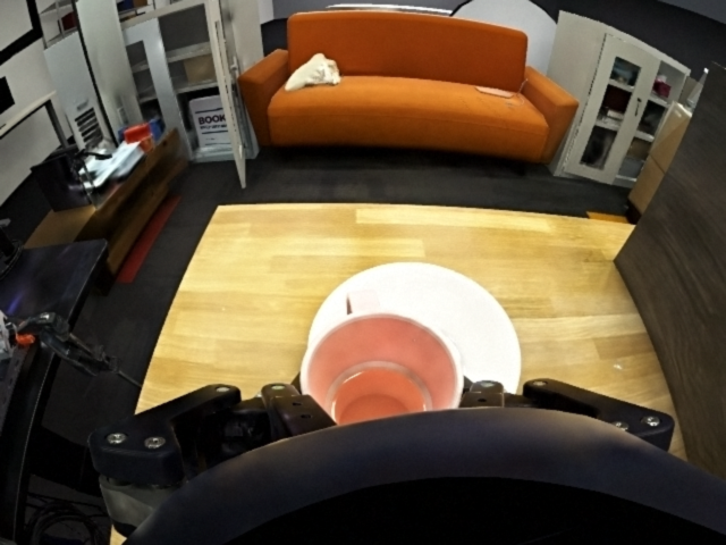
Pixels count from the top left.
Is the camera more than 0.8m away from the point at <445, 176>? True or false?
True
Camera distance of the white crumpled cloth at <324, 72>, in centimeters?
164cm
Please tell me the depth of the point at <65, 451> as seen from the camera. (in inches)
11in
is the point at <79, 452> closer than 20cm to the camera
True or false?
False
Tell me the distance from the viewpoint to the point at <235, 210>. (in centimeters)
41cm
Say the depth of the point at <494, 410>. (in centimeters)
2cm
